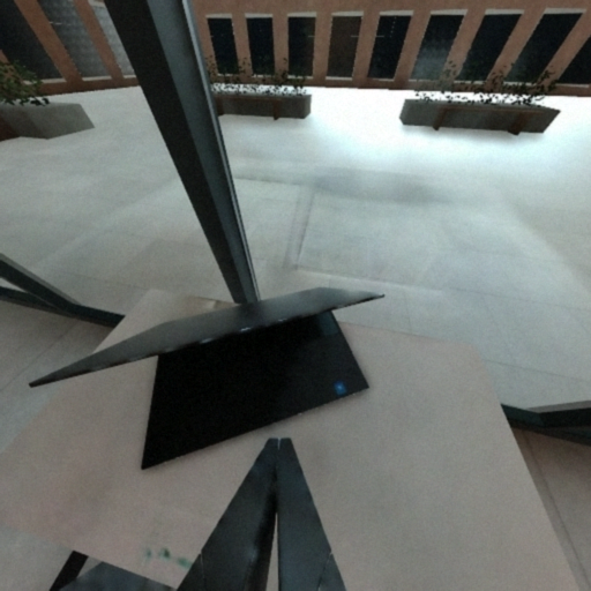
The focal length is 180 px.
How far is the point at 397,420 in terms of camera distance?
1.035ft

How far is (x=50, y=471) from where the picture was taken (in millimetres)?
272

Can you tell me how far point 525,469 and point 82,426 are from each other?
711 mm

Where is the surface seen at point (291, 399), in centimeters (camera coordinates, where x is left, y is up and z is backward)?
(0.7, -18.2, -31.8)

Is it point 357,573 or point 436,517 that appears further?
point 436,517

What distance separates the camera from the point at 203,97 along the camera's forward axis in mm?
258

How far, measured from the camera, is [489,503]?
25.7 cm

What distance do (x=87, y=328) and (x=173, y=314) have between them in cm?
136.3

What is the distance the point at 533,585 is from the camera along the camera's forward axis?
8.54 inches

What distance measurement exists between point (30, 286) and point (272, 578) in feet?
5.519

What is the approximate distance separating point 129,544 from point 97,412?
0.639 ft

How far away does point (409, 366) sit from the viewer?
372 millimetres

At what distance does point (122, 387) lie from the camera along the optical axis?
34.3cm

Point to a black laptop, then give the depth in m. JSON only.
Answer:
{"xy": [253, 381], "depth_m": 0.335}

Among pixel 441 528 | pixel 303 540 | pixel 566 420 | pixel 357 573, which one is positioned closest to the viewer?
pixel 303 540

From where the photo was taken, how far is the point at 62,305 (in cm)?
114.9

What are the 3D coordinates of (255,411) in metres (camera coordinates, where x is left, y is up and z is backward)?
(0.067, -0.195, -0.307)

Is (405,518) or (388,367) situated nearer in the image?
(405,518)
